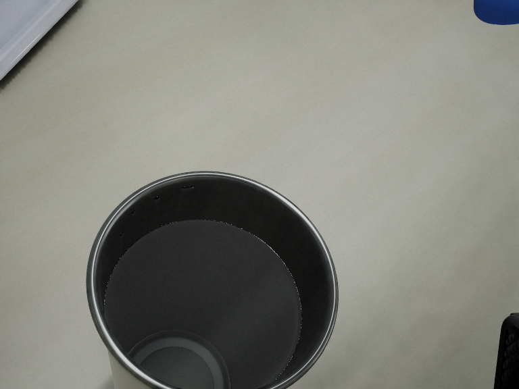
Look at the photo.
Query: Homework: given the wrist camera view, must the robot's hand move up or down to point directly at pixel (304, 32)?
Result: Camera frame says up.
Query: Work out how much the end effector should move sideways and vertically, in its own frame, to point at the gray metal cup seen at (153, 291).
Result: Go 1.4 inches to the left and 1.7 inches down.
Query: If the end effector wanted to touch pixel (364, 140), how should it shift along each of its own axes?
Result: The fingertips will meet pixel (364, 140) after a gripper-frame move of 3.4 inches to the right, 1.1 inches down and 14.5 inches forward.
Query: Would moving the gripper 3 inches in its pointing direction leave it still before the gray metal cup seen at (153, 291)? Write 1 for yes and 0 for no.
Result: 1
